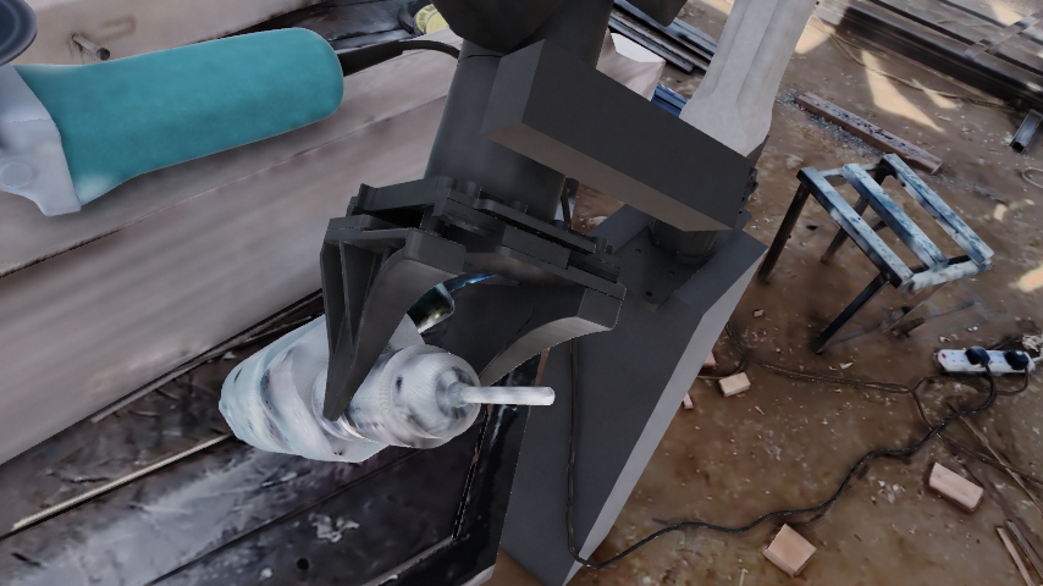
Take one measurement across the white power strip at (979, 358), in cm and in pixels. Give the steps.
Actual size ≈ 22.0 cm
Opposite edges: (934, 358), (1031, 360)
Size in the image = √((1031 - 934)² + (360 - 358)²) = 97 px
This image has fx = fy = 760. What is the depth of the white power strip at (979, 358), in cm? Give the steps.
Distance = focal length · actual size / size in the image = 760 · 22.0 / 97 = 172.4 cm
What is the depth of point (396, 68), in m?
0.59
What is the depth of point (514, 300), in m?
0.33
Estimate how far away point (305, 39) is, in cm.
48.3
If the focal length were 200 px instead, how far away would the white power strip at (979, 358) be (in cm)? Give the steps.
Distance = focal length · actual size / size in the image = 200 · 22.0 / 97 = 45.4 cm
